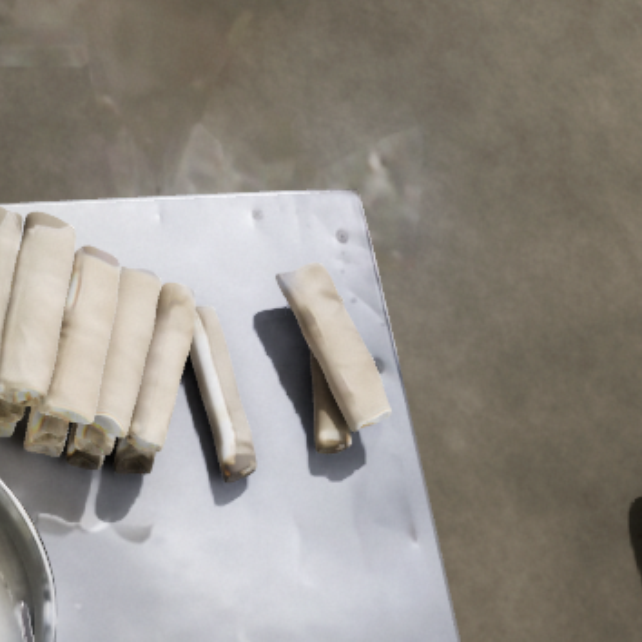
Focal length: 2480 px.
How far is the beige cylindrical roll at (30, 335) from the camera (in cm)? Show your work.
Physical size ≈ 10.5 cm
Edge pixels: (18, 404), (52, 216)
Apparent size = √((52 − 18)² + (404 − 216)²) = 191 px
Distance from the camera = focal length × physical size / apparent size = 2480 × 10.5 / 191 = 136.3 cm
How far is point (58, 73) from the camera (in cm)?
216.9
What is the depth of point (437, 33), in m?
2.316
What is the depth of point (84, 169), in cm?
214.1
